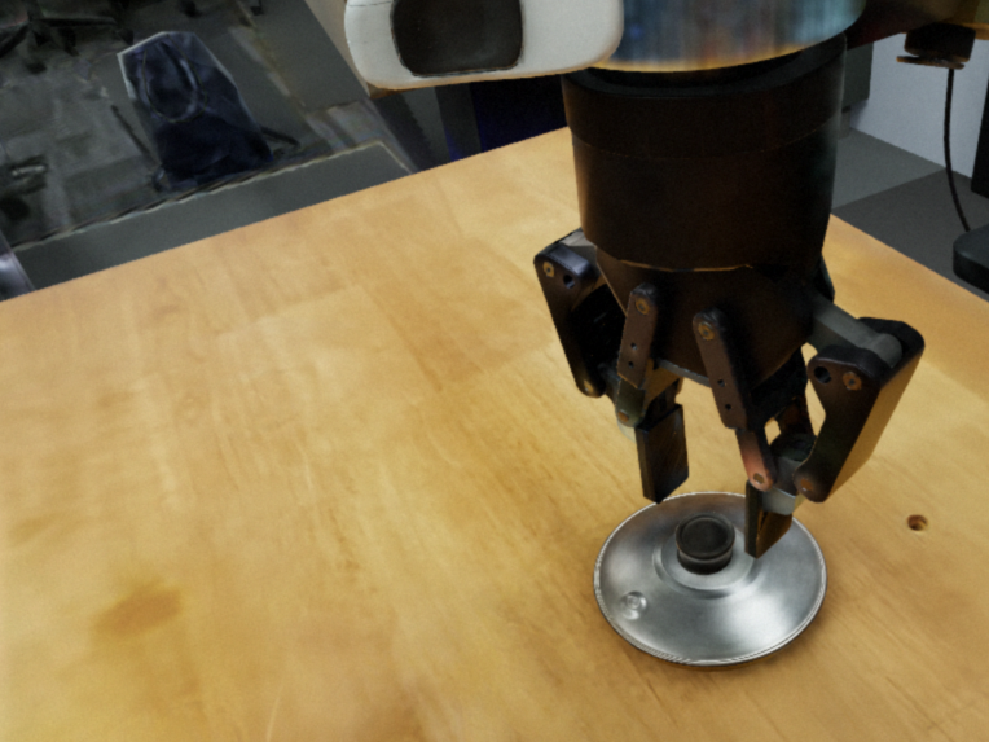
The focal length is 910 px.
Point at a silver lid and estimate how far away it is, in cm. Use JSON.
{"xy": [659, 579], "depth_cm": 36.6}
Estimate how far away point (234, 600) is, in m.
0.41
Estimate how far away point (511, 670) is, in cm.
36.2
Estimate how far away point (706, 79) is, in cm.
22.0
